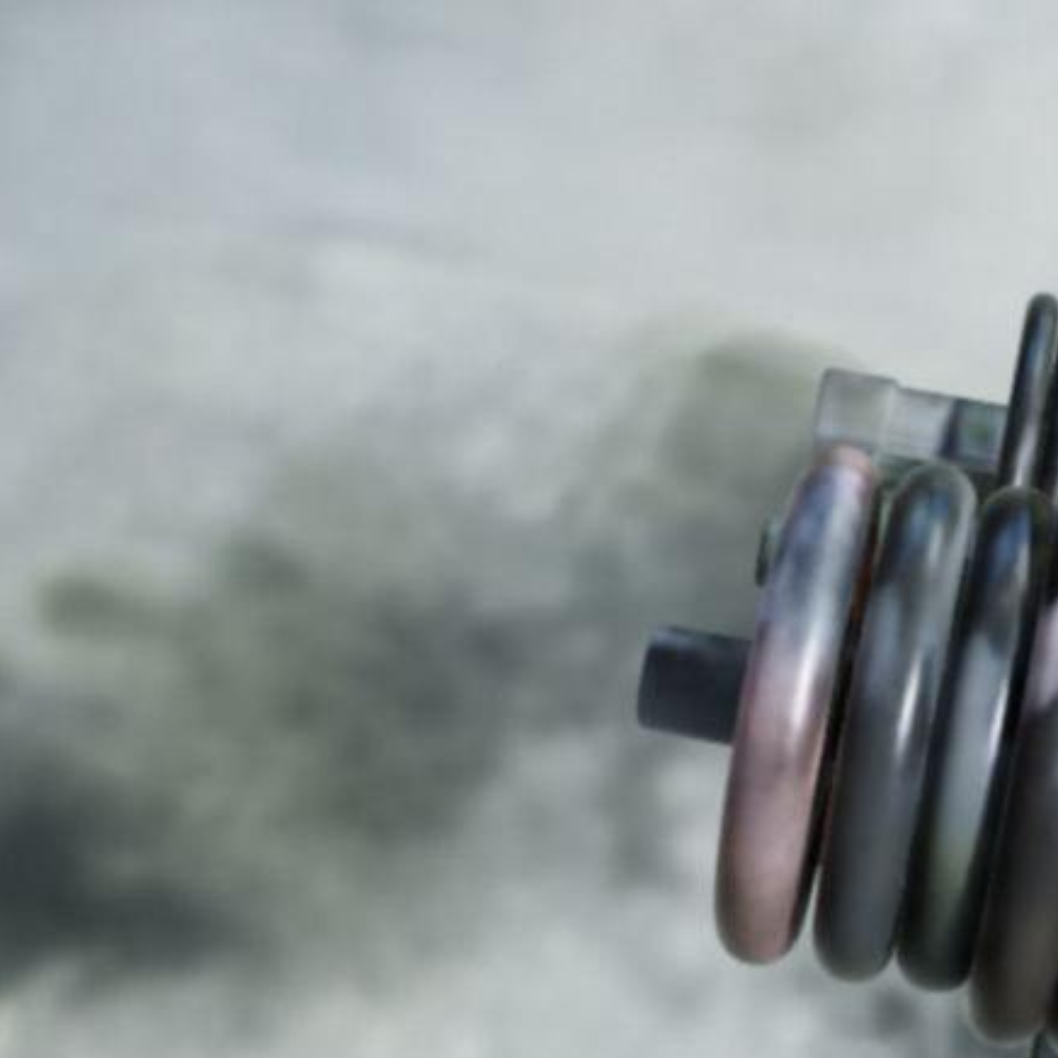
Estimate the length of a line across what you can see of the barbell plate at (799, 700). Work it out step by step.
Real size ~ 11.7 cm
Edges: (745, 963), (843, 446)
Apparent size = sqrt((843 - 745)**2 + (963 - 446)**2) = 526 px
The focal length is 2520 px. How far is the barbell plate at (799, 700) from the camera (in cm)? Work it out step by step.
Depth = focal length * real size / apparent size = 2520 * 11.7 / 526 = 56.1 cm
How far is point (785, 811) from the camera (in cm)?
53.3
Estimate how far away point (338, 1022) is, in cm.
157.7
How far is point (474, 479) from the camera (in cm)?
167.1
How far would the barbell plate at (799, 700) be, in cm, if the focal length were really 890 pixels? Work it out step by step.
Depth = focal length * real size / apparent size = 890 * 11.7 / 526 = 19.8 cm
